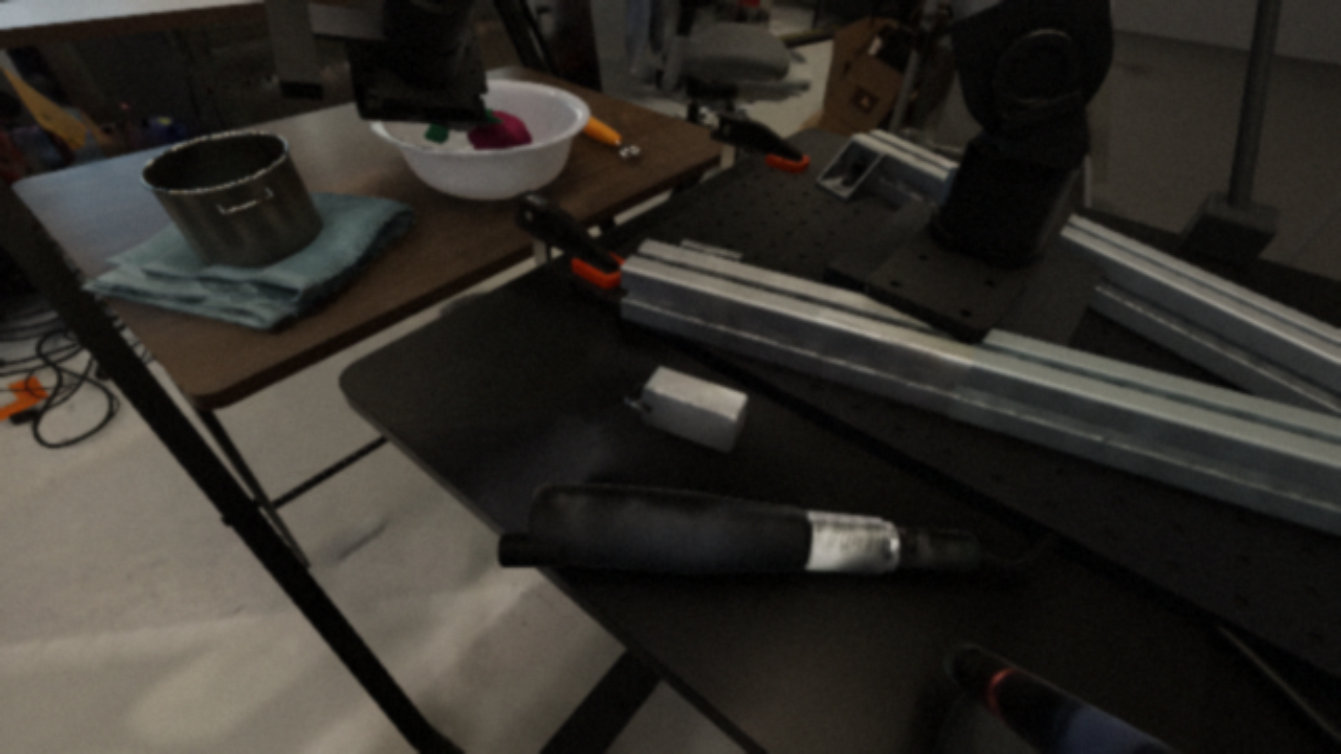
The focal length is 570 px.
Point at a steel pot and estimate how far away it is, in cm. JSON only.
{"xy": [242, 202], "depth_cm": 39.9}
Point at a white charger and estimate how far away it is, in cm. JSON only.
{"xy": [692, 409], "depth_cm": 29.7}
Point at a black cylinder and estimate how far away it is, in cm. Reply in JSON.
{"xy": [671, 535], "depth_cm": 23.3}
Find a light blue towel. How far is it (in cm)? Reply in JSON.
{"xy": [156, 262], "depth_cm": 43.1}
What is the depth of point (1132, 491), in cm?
28.6
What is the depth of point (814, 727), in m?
0.21
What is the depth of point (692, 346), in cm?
35.7
